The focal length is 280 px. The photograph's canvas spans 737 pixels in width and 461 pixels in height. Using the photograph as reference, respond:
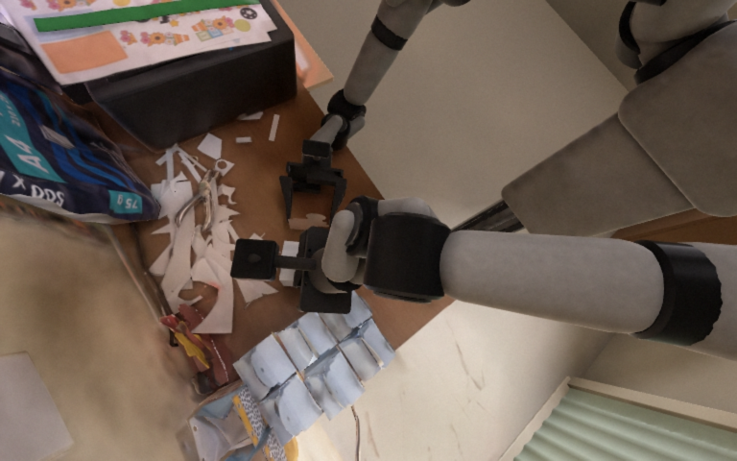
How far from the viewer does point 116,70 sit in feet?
1.315

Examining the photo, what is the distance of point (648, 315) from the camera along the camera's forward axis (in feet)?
0.528

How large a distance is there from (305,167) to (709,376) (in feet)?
5.862

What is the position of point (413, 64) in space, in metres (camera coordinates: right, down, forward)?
(0.310, -1.150, 1.958)

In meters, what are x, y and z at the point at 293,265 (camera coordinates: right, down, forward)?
(-0.081, 0.038, 0.303)

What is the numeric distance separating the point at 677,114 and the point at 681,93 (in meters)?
0.023

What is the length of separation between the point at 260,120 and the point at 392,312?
0.483m

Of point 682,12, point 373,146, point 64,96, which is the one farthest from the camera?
point 373,146

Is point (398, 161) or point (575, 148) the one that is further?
point (398, 161)

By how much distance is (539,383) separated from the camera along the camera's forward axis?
4.916 ft

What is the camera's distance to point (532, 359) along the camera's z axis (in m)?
1.528

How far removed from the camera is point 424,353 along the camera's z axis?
1.419m

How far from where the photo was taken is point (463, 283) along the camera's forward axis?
19.0 centimetres

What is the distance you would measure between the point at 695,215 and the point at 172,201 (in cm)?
217.2

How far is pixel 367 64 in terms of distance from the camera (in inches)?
19.36

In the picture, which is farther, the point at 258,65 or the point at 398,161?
the point at 398,161

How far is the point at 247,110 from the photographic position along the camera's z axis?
22.67 inches
